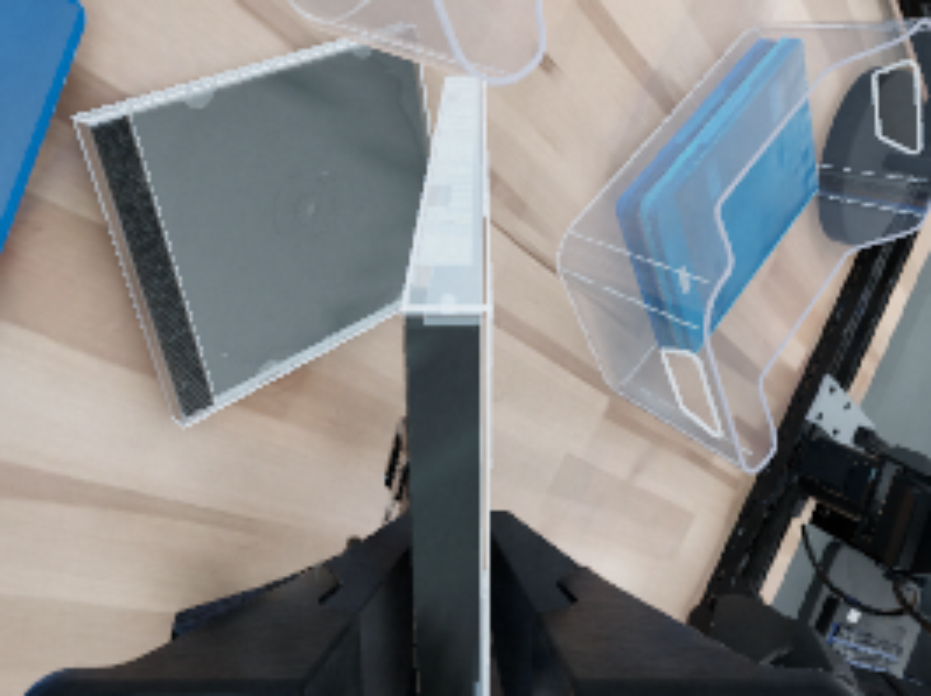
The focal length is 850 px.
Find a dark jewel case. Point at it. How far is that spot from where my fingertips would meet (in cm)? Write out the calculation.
Where the fingertips would meet: pixel (457, 523), depth ≈ 15.3 cm
Dark jewel case: pixel (460, 508), depth ≈ 10.9 cm
Forward = object depth - fingertip depth = 10.9 - 15.3 = -4.4 cm
Right of the fingertips ≈ 0.1 cm
Down from the fingertips ≈ -1.6 cm
Total distance = sqrt(forward^2 + right^2 + down^2) = sqrt((-4.4)^2 + 0.1^2 + (-1.6)^2) = 4.7 cm
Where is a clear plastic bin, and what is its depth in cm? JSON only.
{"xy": [670, 229], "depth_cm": 44.5}
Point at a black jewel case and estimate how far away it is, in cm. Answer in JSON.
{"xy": [323, 222], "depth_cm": 35.4}
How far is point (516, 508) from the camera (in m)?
0.52
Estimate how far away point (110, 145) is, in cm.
28.6
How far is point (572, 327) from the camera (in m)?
0.51
